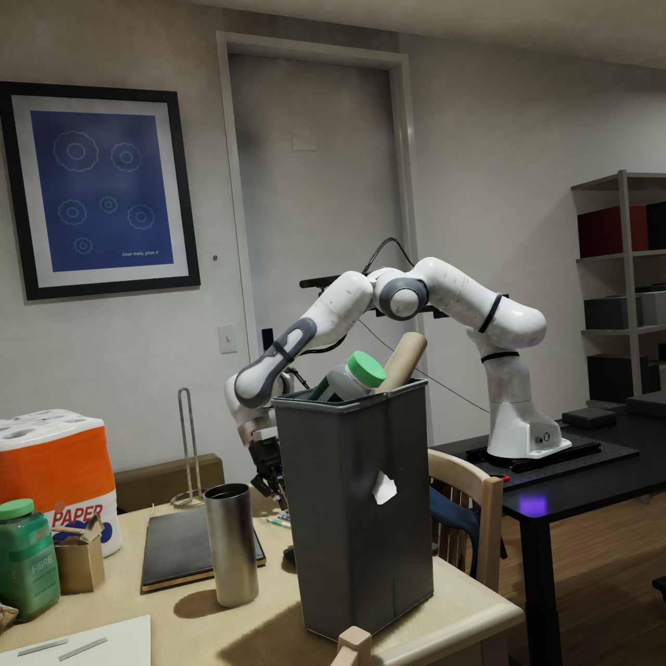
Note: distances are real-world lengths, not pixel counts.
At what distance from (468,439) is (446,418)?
3.471 feet

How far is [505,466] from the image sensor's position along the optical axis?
1433 mm

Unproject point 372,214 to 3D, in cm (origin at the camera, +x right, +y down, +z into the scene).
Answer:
(19.8, -58.8, 271.5)

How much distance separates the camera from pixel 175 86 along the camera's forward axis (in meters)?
2.216

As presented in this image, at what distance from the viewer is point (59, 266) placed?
2033 mm

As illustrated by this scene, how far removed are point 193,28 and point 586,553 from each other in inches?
112.57

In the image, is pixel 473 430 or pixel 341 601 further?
pixel 473 430

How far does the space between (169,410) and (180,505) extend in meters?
0.842

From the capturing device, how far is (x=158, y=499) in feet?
6.907

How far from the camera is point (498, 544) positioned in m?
1.137

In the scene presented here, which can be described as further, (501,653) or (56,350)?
(56,350)

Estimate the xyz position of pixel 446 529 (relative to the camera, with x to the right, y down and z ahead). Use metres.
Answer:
(0.282, 0.487, 1.356)

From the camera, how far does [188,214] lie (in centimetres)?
222.2

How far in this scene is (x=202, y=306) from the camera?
227.5 centimetres

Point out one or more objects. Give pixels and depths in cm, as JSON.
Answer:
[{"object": "silver holder", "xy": [191, 491], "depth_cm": 147.8}, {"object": "small carton", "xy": [78, 577], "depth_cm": 103.2}, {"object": "steel tumbler", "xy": [234, 532], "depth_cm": 92.1}, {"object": "grey bin", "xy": [348, 588], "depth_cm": 77.1}]

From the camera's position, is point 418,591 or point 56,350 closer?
point 418,591

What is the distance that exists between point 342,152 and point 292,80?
39.0 cm

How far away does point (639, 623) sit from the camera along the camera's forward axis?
197.1 cm
